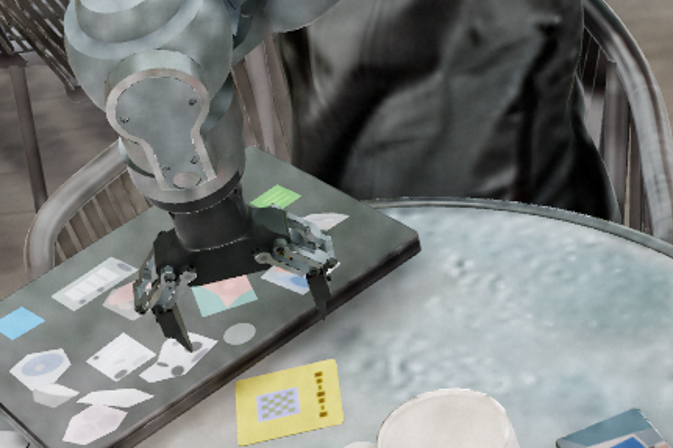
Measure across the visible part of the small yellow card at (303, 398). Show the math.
True span ≈ 8.2 cm
Edge pixels: (236, 414), (340, 390)
Span in the image = √((340 − 236)² + (414 − 390)²) = 107 px
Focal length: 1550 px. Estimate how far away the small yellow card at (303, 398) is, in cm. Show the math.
Distance from the camera = focal length × true span / span in the image = 1550 × 8.2 / 107 = 118.8 cm
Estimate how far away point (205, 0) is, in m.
0.854
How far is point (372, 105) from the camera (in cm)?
149.1
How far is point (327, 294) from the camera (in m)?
1.077
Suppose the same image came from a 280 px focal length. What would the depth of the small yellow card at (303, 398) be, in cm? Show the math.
Distance from the camera = focal length × true span / span in the image = 280 × 8.2 / 107 = 21.5 cm
